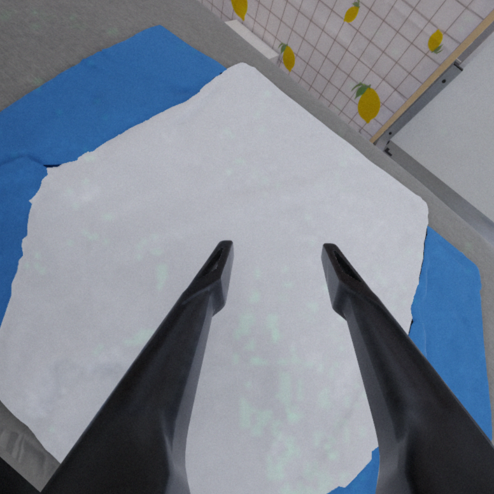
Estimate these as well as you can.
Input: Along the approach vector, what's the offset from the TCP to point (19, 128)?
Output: 11 centimeters along the approach axis.
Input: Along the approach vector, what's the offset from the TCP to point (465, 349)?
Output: 5 centimeters along the approach axis.
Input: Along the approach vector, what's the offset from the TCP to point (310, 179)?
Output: 16 centimeters along the approach axis.
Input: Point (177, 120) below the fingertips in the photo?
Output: No.
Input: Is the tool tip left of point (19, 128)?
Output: no
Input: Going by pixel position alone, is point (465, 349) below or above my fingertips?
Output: In the photo, point (465, 349) is below the fingertips.
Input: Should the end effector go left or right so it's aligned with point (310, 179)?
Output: Point (310, 179)? right.
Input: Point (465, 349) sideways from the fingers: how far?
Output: About 21 centimeters right, I think.
